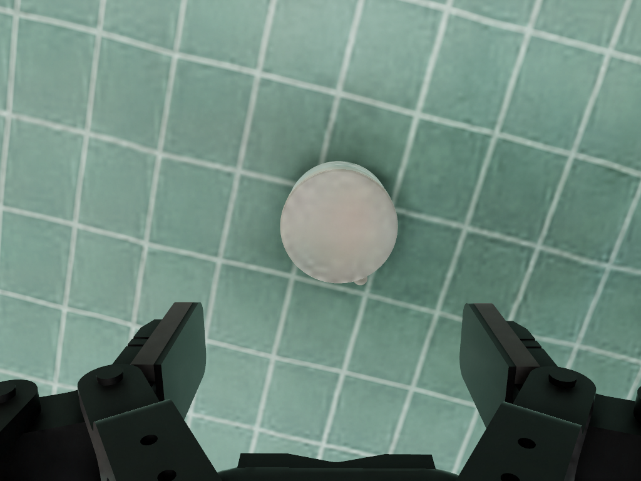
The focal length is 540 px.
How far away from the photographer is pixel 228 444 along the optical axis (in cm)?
30.9

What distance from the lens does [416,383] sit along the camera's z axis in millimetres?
295

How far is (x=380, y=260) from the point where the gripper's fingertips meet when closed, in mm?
95

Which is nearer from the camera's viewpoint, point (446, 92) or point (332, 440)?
point (446, 92)

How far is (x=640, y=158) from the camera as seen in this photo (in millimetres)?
260

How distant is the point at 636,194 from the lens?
26.4cm

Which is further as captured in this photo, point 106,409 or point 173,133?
point 173,133

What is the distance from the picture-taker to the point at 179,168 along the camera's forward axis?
267mm

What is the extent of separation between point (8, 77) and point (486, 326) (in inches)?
9.76

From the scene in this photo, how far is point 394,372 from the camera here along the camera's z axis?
0.294m

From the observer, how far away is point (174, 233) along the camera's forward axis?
0.276 m

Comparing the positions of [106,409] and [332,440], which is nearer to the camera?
[106,409]

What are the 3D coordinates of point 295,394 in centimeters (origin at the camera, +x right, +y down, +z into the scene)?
(-1.4, 8.5, 29.9)

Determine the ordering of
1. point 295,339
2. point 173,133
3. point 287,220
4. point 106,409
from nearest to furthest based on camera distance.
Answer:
point 106,409, point 287,220, point 173,133, point 295,339

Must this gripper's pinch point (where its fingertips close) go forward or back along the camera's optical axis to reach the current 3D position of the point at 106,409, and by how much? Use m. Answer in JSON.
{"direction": "back", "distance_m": 0.057}

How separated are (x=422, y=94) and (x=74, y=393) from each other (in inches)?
7.92

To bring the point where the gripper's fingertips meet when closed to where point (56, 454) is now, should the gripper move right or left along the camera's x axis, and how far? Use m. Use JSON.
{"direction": "left", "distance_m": 0.053}

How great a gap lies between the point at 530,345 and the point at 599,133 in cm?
17.0

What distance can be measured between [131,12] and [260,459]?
227 mm

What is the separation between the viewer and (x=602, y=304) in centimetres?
28.0

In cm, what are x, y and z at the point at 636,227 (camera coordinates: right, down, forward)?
(15.8, -0.7, 26.9)

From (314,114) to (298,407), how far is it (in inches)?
6.30

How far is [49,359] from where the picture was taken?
29.7cm

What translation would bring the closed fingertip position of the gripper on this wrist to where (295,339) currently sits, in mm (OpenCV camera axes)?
(-17, 27, 138)

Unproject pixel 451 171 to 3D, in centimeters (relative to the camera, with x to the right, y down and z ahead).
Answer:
(6.4, -3.4, 26.4)

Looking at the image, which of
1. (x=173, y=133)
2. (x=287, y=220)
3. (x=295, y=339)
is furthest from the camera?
(x=295, y=339)

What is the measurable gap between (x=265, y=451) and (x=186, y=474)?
9.99 inches
